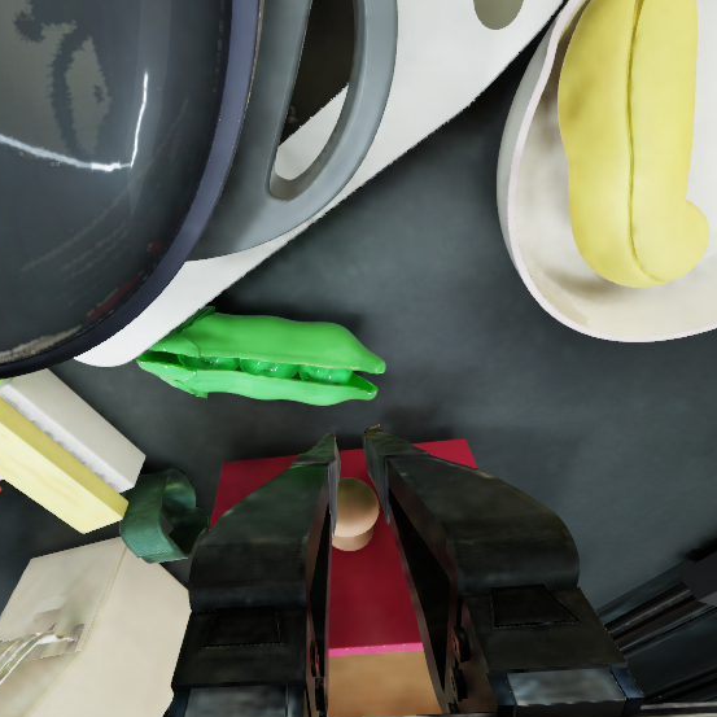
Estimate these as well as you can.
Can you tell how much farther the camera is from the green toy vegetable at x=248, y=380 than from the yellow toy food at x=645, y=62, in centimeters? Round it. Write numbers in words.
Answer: Five centimetres
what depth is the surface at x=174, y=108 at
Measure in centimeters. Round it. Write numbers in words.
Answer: Five centimetres
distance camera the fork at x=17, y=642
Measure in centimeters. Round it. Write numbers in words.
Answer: Sixteen centimetres
